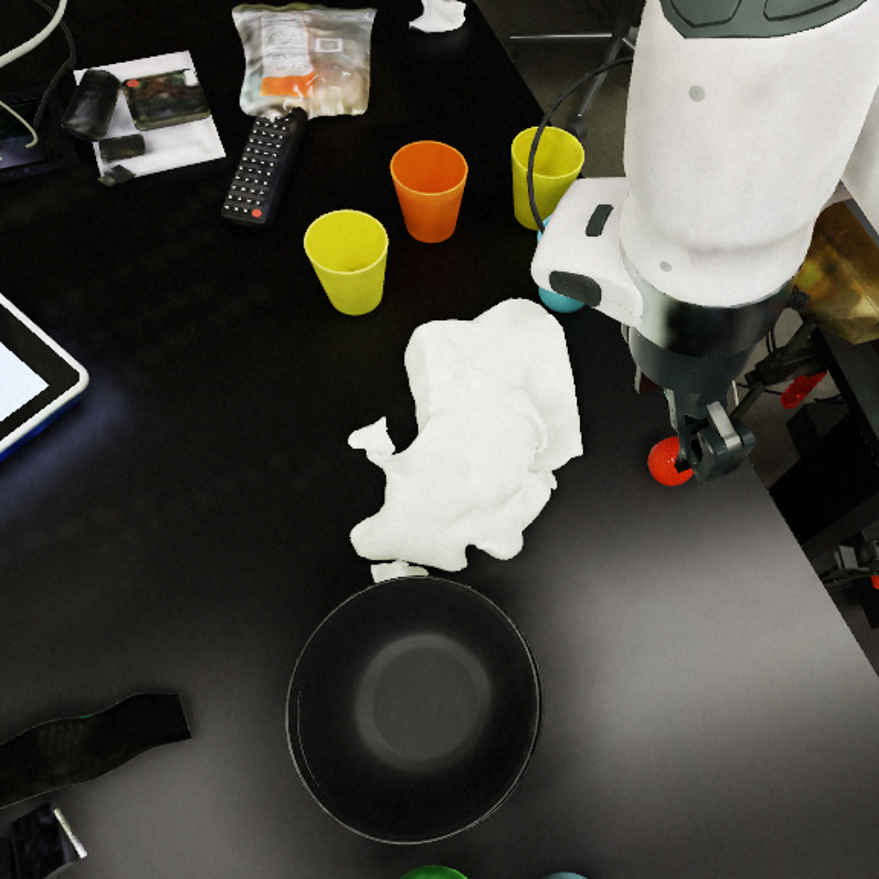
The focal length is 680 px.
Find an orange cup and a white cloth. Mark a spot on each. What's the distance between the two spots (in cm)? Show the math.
Orange cup: at (423, 171), depth ~ 74.8 cm
White cloth: at (487, 397), depth ~ 64.8 cm
Gap across the image ~ 26.5 cm
Depth gap = 74.8 - 64.8 = 10.0 cm
Distance = sqrt(gap across the image**2 + depth gap**2) = sqrt(26.5**2 + 10.0**2) = 28.3 cm
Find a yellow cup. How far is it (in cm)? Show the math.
Pixel: (338, 235)
Edge pixels: (331, 212), (377, 304)
Span in the image = sqrt((377 - 331)**2 + (304 - 212)**2) = 103 px
Physical span ~ 10.1 cm
Depth = focal length * physical span / span in the image = 680 * 10.1 / 103 = 66.7 cm
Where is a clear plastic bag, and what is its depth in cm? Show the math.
Pixel: (313, 72)
Edge pixels: (246, 59), (369, 62)
Span in the image = sqrt((369 - 246)**2 + (62 - 59)**2) = 123 px
Physical span ~ 14.9 cm
Depth = focal length * physical span / span in the image = 680 * 14.9 / 123 = 82.4 cm
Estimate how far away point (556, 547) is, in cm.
62.7
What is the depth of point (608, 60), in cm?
188.8
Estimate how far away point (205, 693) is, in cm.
54.5
